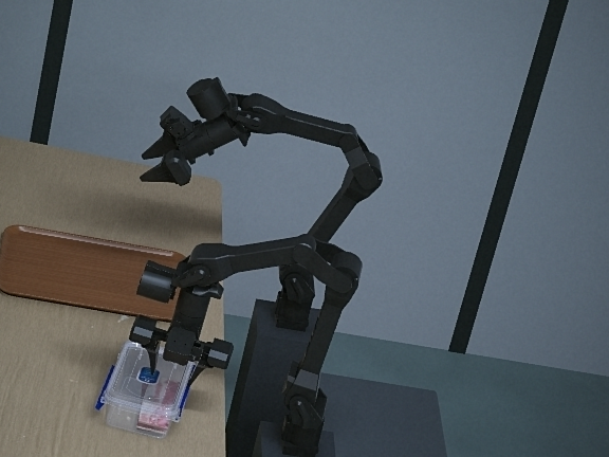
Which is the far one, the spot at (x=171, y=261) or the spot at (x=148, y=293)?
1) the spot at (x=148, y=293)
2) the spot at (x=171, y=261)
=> 2) the spot at (x=171, y=261)
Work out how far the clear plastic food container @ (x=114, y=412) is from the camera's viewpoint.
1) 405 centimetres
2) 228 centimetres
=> 1) 405 centimetres
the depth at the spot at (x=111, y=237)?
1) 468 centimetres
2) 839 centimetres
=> 1) 468 centimetres
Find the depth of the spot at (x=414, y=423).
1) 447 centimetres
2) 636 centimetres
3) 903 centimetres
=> 1) 447 centimetres
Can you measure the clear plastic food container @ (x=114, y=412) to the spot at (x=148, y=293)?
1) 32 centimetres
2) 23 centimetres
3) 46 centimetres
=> 2) 23 centimetres
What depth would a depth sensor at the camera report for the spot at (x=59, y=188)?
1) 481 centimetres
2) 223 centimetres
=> 1) 481 centimetres
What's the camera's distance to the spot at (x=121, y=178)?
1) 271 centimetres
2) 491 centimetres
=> 2) 491 centimetres
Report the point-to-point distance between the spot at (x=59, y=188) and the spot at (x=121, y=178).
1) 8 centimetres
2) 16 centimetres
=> 2) 16 centimetres
